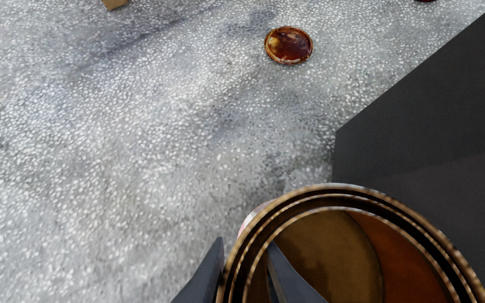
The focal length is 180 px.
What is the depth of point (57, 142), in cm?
32.4
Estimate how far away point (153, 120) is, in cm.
33.5
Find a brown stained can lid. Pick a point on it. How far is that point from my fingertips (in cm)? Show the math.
Where the fingertips would meet: at (243, 243), depth ≈ 10.1 cm
Brown stained can lid: at (276, 47), depth ≈ 38.1 cm
Ahead = object depth − fingertip depth = 38.1 − 10.1 = 28.0 cm
Right of the fingertips ≈ 7.3 cm
Down from the fingertips ≈ -27.6 cm
Straight-line distance = √(ahead² + right² + down²) = √(28.0² + 7.3² + (-27.6)²) = 40.0 cm
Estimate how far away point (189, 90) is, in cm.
35.4
